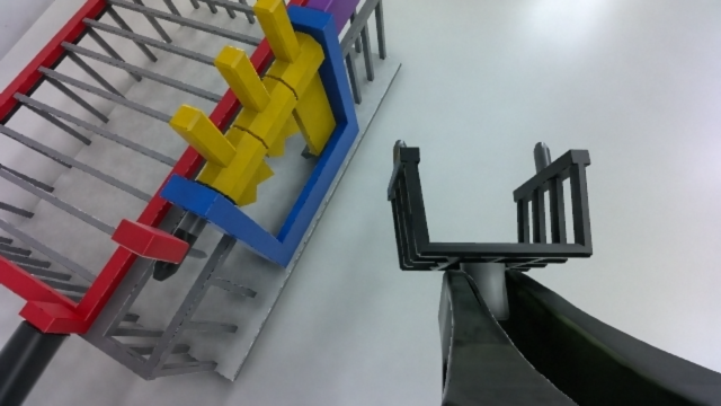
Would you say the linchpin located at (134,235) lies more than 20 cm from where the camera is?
No.
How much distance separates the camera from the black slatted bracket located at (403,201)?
11.5 cm.
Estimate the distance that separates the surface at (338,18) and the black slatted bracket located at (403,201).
10.7 cm.
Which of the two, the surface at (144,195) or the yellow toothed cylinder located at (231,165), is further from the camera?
The surface at (144,195).
